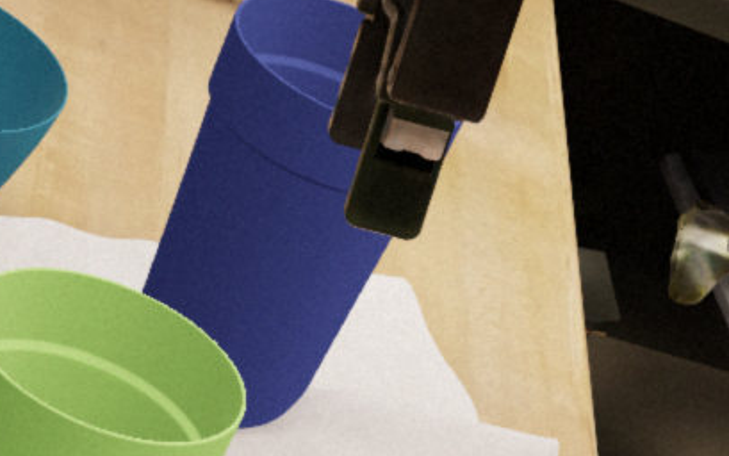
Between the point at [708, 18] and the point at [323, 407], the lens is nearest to the point at [323, 407].
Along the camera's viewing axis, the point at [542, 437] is 1.67 meters out.
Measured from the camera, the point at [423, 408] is 1.64 meters away.
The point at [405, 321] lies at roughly 1.74 meters from the camera.
